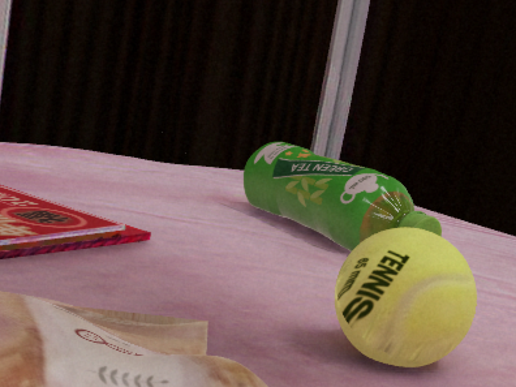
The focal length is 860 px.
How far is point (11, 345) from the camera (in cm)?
22.3
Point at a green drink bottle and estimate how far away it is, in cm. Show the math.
Position in the image: (351, 200)
Opposite edges: (311, 227), (341, 161)
Apparent span = √((341 − 311)² + (227 − 161)²) = 72 px
Real span ≈ 6.0 cm
Depth = focal length × real span / apparent span = 860 × 6.0 / 72 = 71.7 cm
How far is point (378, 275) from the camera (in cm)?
38.8
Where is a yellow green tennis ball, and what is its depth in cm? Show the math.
Position in the image: (434, 300)
Opposite edges: (334, 297), (476, 297)
Apparent span = 476 − 334 = 142 px
Real span ≈ 6.5 cm
Depth = focal length × real span / apparent span = 860 × 6.5 / 142 = 39.4 cm
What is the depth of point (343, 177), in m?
0.679
